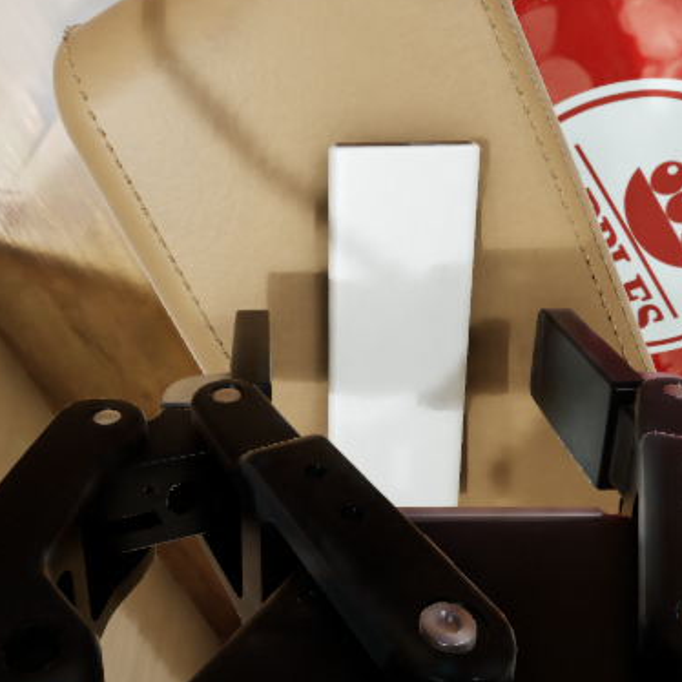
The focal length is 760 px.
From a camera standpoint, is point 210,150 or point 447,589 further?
point 210,150

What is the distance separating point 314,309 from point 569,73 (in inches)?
9.79

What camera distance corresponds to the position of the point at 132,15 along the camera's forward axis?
158 mm

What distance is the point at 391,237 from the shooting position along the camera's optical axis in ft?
0.545

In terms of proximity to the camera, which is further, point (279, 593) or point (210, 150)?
point (210, 150)

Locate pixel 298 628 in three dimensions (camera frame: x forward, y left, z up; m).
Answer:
(0.082, 0.005, -0.029)

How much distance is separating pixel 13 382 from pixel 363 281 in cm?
83.2

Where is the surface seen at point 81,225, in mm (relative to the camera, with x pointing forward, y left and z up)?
(853, 304, 137)

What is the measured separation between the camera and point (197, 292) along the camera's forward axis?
6.98 inches

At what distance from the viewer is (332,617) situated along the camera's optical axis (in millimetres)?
84

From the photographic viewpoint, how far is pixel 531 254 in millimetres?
181

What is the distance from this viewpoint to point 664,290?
1.386 feet

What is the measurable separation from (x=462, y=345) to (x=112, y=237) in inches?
29.74

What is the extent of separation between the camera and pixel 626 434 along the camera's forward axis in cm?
13.5

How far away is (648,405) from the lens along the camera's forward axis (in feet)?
0.405

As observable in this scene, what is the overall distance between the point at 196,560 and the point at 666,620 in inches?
41.29
